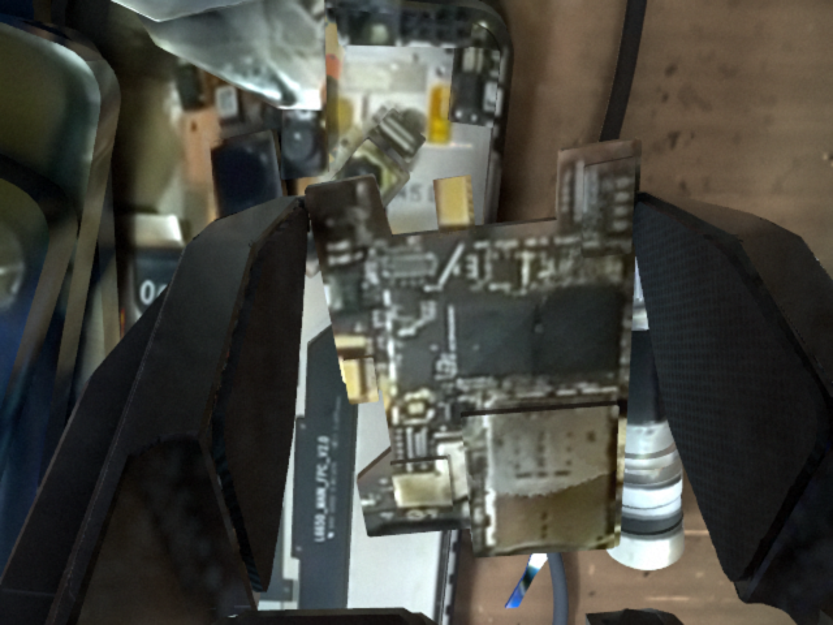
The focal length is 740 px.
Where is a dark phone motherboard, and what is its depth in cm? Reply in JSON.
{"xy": [480, 360], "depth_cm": 11.4}
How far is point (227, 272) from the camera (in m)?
0.072
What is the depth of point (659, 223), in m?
0.095
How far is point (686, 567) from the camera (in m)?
0.173
